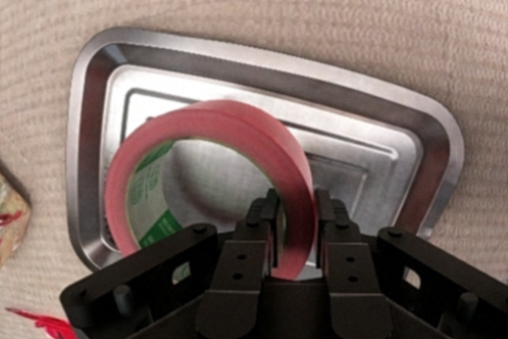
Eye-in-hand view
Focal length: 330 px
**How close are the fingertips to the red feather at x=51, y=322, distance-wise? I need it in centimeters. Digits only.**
31.0

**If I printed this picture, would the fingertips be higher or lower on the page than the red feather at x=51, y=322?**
higher

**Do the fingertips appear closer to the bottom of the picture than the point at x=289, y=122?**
yes

